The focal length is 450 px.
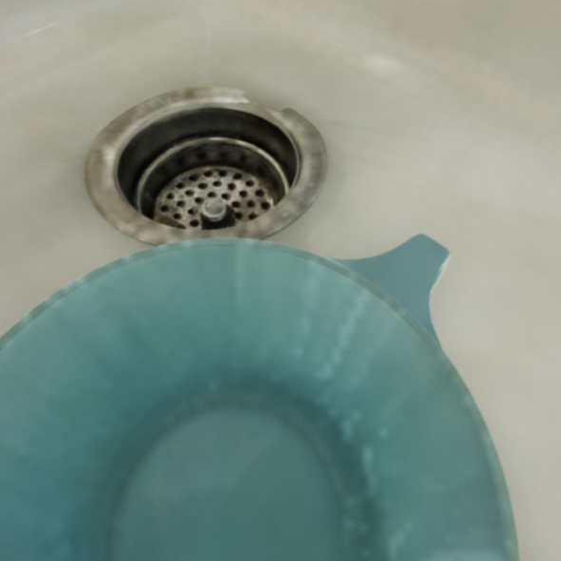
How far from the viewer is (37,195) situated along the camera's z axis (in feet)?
0.64

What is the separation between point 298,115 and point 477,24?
96 millimetres

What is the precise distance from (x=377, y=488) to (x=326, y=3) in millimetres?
248

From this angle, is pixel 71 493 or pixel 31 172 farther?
pixel 31 172

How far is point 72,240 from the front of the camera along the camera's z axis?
0.18 m

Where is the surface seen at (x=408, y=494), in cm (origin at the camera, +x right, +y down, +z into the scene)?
(2.9, 4.8, 11.0)

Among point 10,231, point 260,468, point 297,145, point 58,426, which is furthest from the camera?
point 297,145

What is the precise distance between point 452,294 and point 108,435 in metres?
0.13

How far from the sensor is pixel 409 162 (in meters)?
0.21

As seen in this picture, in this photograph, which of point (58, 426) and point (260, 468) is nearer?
point (58, 426)

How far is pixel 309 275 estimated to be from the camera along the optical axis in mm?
107

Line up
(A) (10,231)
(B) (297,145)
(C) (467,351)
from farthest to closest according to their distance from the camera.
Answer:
1. (B) (297,145)
2. (A) (10,231)
3. (C) (467,351)

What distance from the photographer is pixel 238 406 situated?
144 millimetres

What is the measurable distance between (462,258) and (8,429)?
160 millimetres

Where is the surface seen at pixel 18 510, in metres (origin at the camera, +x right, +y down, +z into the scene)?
(-0.056, 0.048, 0.102)

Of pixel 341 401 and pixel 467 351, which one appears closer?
pixel 341 401

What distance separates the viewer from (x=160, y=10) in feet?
0.87

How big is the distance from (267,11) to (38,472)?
10.63 inches

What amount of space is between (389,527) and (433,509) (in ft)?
0.07

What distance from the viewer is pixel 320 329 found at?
12.0 centimetres

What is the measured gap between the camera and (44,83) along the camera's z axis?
0.23 metres

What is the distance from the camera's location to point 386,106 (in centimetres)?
22.8

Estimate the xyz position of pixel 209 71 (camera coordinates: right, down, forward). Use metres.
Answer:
(-0.041, -0.122, 0.248)
